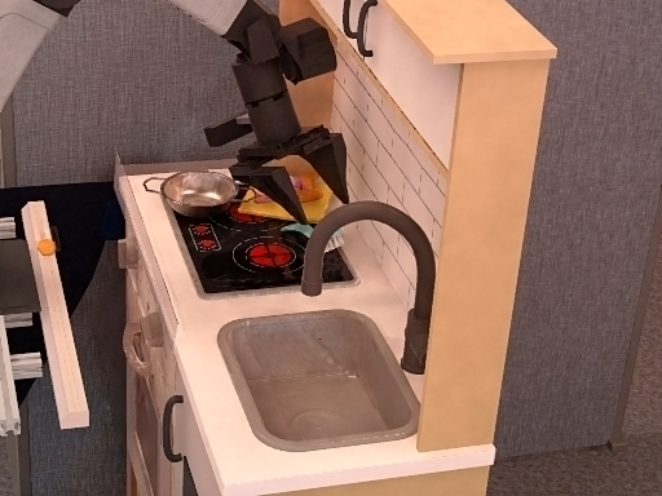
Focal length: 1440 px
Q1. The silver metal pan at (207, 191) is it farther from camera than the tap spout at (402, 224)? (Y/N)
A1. Y

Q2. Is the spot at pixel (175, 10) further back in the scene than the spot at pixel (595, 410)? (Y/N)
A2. N

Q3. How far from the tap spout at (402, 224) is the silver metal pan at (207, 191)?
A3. about 0.46m

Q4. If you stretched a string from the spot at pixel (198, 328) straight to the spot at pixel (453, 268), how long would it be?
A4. about 0.39m

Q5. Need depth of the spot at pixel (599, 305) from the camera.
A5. about 2.37m

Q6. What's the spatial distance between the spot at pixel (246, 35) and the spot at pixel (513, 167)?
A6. about 0.49m

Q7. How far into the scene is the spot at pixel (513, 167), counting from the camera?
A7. about 1.30m

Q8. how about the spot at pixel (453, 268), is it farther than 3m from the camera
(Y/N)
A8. N

